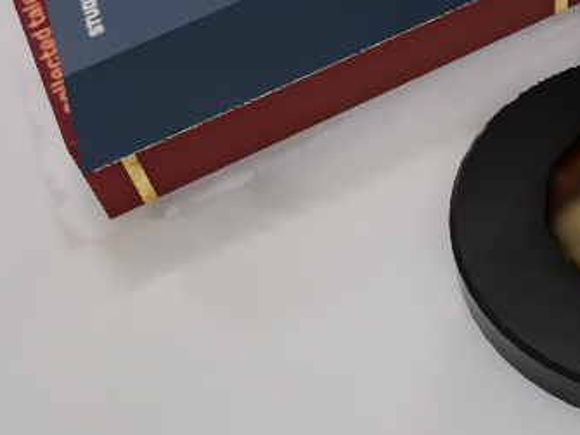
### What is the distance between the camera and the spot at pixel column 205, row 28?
31.5 cm

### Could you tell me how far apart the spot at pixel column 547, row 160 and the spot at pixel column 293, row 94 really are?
9.5 cm

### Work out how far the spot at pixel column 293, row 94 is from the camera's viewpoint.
36.4 cm

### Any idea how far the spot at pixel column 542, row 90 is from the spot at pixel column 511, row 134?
2.2 cm

